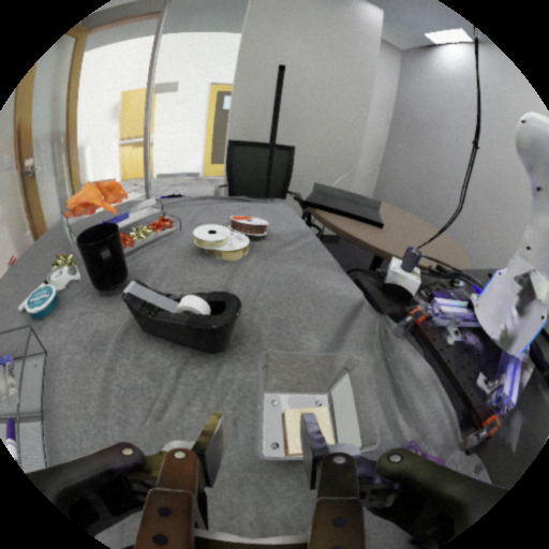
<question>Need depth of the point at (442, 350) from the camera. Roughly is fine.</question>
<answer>about 29 centimetres</answer>
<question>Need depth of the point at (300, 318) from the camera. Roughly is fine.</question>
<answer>about 34 centimetres</answer>
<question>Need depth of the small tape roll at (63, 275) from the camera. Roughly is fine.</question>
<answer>about 29 centimetres</answer>
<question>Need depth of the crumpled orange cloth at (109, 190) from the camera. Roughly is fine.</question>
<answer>about 43 centimetres</answer>
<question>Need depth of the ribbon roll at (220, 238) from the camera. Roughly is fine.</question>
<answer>about 44 centimetres</answer>
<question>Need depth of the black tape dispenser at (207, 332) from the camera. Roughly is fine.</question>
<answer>about 23 centimetres</answer>
